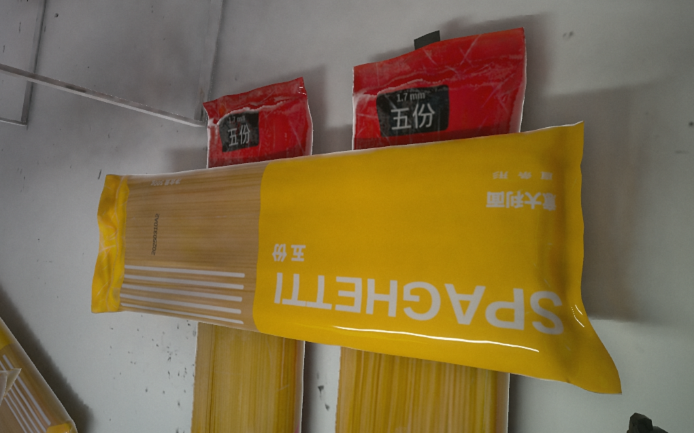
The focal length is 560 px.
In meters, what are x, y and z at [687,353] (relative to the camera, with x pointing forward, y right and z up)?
(0.194, 0.117, -0.047)

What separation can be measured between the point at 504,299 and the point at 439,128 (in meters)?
0.08

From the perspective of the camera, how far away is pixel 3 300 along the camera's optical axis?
1.788ft

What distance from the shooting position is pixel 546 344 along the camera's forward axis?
180 millimetres

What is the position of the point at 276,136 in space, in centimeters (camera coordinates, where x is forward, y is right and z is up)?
(28.9, -3.6, 4.1)

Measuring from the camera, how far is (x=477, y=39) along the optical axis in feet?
0.75

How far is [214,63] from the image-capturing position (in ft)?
1.23

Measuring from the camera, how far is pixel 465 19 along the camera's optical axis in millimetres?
260

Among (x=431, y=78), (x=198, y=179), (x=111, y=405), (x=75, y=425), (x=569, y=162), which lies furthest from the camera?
(x=75, y=425)

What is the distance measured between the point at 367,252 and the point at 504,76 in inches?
3.45

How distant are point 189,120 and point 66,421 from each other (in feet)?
0.80

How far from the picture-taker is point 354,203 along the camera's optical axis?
232mm

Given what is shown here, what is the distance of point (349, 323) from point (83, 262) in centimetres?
31.5

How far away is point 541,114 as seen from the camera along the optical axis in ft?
0.77

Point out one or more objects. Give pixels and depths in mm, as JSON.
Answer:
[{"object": "white shelf", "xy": [214, 15], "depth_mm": 375}]

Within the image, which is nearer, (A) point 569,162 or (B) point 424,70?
(A) point 569,162

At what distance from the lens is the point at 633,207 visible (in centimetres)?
20.9

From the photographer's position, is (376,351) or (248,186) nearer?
(376,351)
